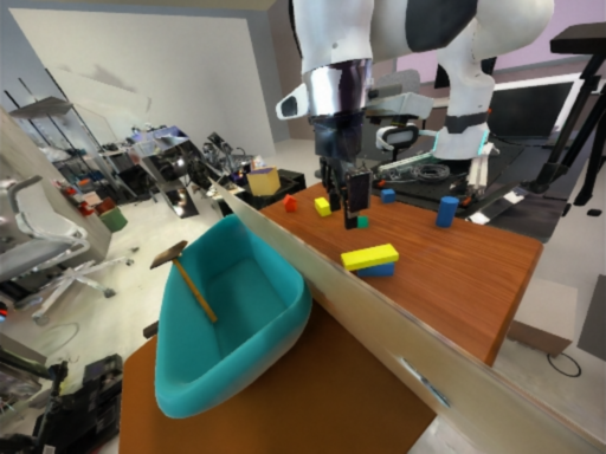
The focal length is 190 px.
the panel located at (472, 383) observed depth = 0.112 meters.
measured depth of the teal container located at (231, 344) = 0.419 meters.
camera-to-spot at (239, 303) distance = 0.506 meters.
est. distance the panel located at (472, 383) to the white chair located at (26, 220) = 2.130 meters.
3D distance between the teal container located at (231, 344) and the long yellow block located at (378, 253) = 0.366 meters.
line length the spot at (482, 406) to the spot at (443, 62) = 0.899 meters.
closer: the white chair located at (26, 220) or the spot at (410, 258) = The spot at (410, 258).
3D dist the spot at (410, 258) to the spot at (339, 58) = 0.331 meters.
